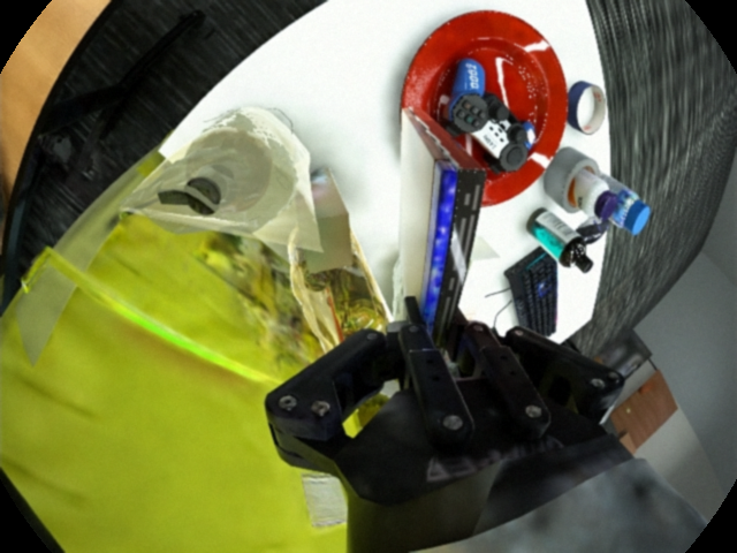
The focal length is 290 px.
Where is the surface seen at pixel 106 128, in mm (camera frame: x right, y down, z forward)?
(-946, -534, 640)

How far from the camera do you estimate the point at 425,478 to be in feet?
0.179

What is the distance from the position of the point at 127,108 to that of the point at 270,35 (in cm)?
55.7

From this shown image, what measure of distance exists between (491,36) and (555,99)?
0.444 feet

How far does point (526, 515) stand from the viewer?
2.5cm

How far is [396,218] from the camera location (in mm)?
375

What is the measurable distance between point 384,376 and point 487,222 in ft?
1.242

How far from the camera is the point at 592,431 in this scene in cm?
6.1

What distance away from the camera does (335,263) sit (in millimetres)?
258

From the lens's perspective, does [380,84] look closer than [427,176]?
No

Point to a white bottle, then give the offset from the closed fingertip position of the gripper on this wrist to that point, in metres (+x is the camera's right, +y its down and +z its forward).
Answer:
[582, 182], offset (0.289, -0.162, 0.173)

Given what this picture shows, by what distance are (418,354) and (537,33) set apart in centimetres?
38.0

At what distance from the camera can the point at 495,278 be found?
524 millimetres

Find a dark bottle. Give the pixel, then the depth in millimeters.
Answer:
(552, 239), 393 millimeters

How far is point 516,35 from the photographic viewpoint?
21.9cm

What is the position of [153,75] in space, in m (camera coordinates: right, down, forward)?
(-0.712, -0.666, 0.605)

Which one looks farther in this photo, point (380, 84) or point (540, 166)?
point (540, 166)

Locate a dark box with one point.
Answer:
(443,221)

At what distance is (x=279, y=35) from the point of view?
7.75 inches

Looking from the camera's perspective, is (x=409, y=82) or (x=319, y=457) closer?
(x=319, y=457)
